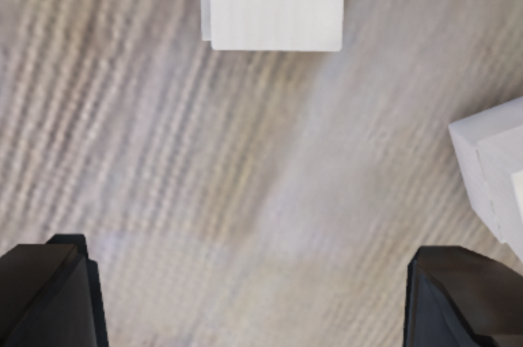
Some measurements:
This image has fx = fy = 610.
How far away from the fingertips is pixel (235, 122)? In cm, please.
~9.9 centimetres
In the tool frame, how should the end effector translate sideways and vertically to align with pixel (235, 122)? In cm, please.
left by 1.0 centimetres, up by 1.0 centimetres
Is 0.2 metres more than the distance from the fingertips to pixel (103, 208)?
yes
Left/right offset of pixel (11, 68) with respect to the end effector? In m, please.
left by 0.077 metres
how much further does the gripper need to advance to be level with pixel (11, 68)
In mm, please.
~99 millimetres
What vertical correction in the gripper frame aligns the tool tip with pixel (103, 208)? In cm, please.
down by 1.8 centimetres
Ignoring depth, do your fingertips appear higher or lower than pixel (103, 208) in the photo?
lower
